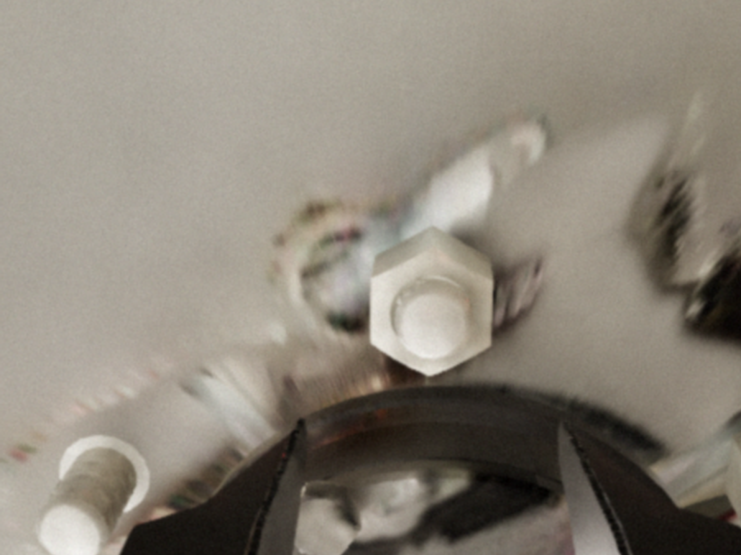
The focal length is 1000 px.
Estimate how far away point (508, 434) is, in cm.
17.4
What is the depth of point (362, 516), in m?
0.162
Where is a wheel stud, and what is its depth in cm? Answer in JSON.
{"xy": [86, 519], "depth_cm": 16.7}
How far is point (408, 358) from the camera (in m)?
0.162
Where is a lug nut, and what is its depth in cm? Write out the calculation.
Pixel: (408, 261)
Edges: (432, 226), (432, 376)
Span in the image = 376 − 226 = 150 px
Physical span ≈ 2.5 cm
Distance from the camera = focal length × physical span / span in the image = 1000 × 2.5 / 150 = 16.7 cm
